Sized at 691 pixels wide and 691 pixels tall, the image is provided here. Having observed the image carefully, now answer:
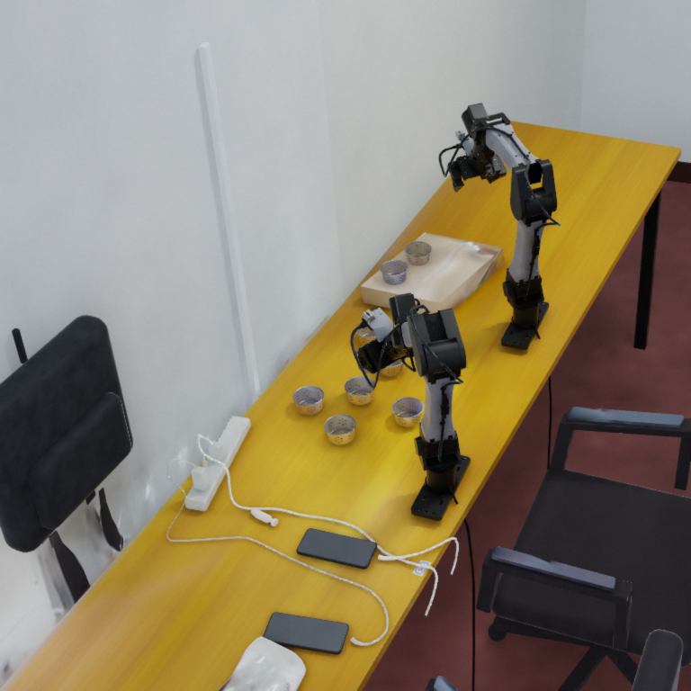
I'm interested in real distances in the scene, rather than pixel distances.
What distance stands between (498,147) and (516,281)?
32.9 centimetres

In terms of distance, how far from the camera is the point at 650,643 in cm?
204.4

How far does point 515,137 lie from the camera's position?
2.926 metres

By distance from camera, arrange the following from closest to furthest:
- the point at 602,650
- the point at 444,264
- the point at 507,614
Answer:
1. the point at 507,614
2. the point at 602,650
3. the point at 444,264

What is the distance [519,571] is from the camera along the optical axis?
8.808 feet

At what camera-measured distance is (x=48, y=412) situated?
2184mm

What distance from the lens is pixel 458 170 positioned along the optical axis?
3158mm

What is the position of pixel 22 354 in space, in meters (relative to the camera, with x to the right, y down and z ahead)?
(-0.568, 0.017, 2.182)

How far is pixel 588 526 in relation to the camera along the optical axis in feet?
9.794

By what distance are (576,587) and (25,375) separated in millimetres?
1243

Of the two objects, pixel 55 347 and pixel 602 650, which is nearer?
pixel 55 347

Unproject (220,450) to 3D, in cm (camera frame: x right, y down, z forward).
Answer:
(-27.7, 23.3, 276.0)

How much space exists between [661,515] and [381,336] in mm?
831

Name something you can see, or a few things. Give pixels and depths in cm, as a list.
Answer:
- phone (327, 636): 237.9 cm
- power strip (210, 477): 273.3 cm
- armchair (668, 645): 203.4 cm
- white charging cable (363, 644): 236.2 cm

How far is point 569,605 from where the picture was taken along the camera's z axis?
2796 millimetres

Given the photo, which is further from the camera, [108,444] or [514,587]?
[514,587]

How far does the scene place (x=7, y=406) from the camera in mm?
2098

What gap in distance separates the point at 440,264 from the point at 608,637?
107.6cm
